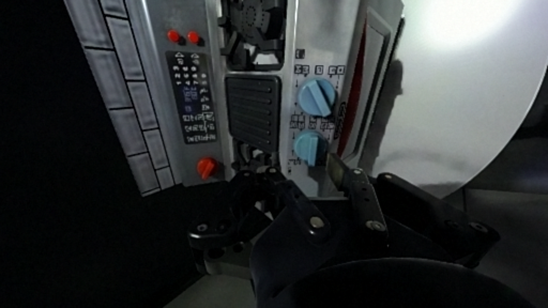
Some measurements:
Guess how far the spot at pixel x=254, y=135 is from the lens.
25.2 cm
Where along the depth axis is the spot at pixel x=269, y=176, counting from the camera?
11.6 cm
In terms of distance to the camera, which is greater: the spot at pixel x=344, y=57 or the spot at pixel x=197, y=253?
the spot at pixel x=344, y=57
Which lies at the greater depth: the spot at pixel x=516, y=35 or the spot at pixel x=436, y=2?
the spot at pixel x=436, y=2
